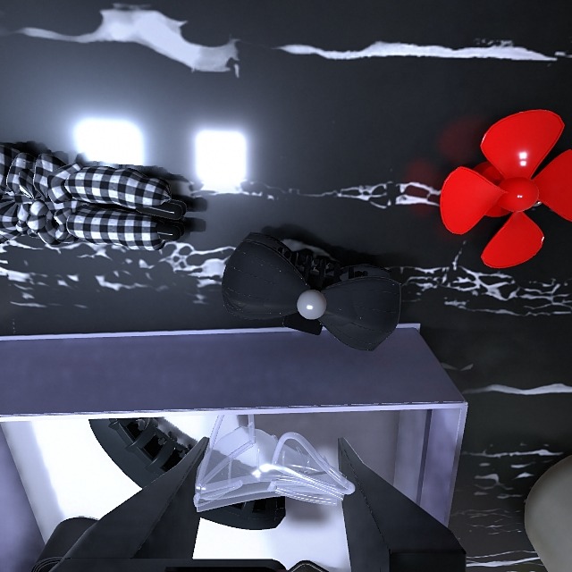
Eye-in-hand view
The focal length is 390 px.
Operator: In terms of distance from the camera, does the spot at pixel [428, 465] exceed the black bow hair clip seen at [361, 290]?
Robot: Yes.
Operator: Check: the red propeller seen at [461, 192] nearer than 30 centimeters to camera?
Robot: Yes.
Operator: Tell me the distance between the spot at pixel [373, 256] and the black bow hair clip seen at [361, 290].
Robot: 0.038 meters.
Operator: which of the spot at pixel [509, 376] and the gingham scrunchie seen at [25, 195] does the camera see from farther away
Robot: The spot at pixel [509, 376].
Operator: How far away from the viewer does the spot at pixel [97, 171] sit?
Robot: 0.147 meters.
